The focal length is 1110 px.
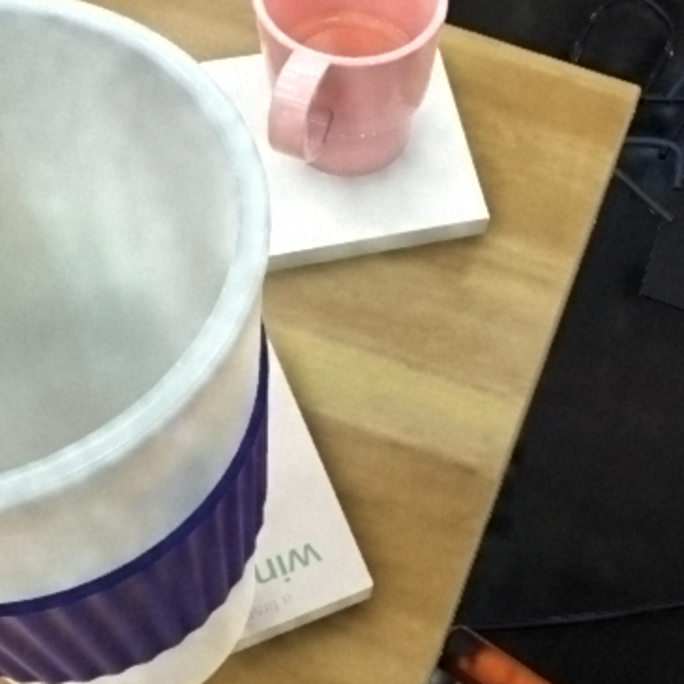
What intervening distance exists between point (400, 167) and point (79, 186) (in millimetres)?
209

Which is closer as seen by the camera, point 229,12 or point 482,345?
point 482,345

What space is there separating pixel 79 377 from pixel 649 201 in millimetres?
1130

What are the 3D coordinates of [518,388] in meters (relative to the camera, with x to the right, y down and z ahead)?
(0.060, 0.016, 0.373)

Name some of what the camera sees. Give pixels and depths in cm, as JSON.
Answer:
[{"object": "pink cup", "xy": [321, 47], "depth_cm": 39.0}]

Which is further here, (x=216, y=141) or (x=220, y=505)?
(x=220, y=505)

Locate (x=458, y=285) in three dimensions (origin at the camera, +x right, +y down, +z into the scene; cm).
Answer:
(4.1, -2.0, 39.3)

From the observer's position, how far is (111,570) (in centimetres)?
17.6

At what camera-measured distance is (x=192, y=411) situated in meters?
0.151

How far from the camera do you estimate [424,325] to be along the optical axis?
1.264ft

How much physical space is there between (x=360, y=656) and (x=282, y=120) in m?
0.162

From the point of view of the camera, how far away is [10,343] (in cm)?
24.9

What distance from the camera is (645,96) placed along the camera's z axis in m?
1.380

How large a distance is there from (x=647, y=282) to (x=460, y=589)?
0.973 meters

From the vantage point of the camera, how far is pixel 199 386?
146mm

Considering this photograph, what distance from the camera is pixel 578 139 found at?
427 mm

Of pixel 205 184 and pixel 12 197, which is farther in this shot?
pixel 12 197

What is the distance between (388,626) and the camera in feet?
1.092
